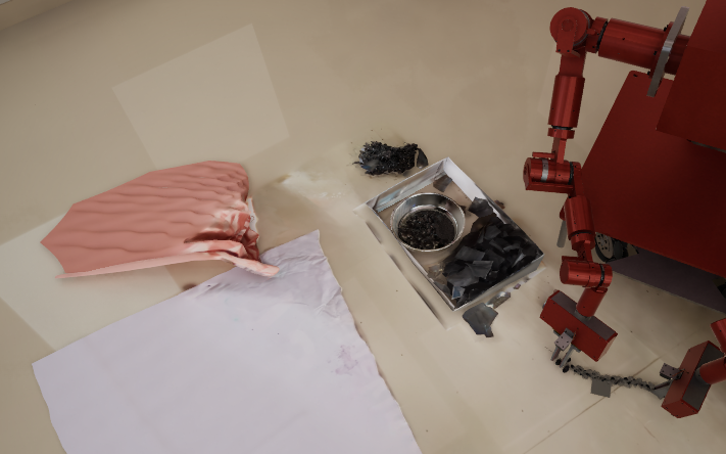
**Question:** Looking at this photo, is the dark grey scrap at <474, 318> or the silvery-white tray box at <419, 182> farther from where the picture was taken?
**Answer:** The silvery-white tray box.

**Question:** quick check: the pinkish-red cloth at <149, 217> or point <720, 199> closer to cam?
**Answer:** Point <720, 199>.

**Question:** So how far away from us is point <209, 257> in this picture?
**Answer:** About 1.78 m.

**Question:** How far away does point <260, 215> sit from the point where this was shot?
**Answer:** About 1.97 m.

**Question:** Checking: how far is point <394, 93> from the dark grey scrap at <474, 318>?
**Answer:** About 0.91 m.

